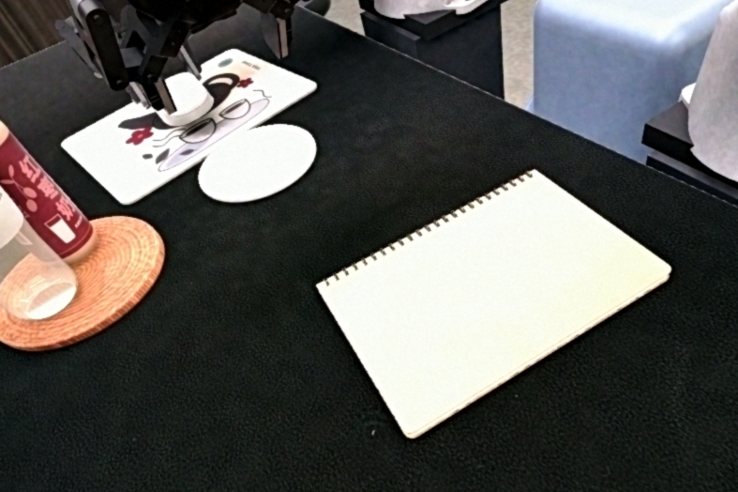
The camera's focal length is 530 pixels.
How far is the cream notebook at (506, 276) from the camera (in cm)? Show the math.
Physical size: about 21.4 cm
Opposite edges: (362, 363), (603, 218)
Size in pixels = sqrt((603 - 362)^2 + (363 - 218)^2) = 281 px
Distance from the camera = focal length * physical size / size in pixels = 530 * 21.4 / 281 = 40.4 cm
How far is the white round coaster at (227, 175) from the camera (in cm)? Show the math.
Physical size: about 12.4 cm
Opposite edges: (203, 190), (312, 136)
Size in pixels = sqrt((312 - 203)^2 + (190 - 136)^2) = 122 px
Distance from the camera = focal length * physical size / size in pixels = 530 * 12.4 / 122 = 53.9 cm
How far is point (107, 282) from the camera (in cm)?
46.1
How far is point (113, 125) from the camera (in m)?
0.66
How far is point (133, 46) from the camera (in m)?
0.33
